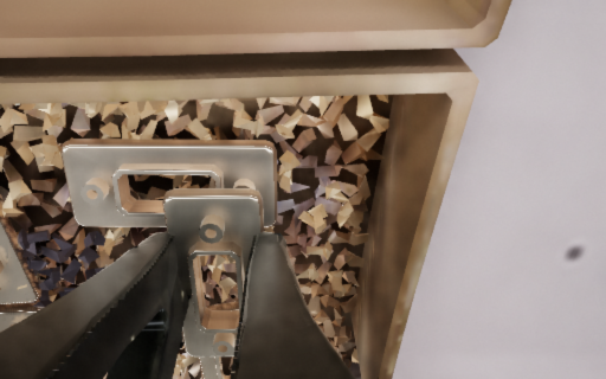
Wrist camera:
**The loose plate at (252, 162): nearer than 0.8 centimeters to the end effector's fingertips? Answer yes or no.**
No.

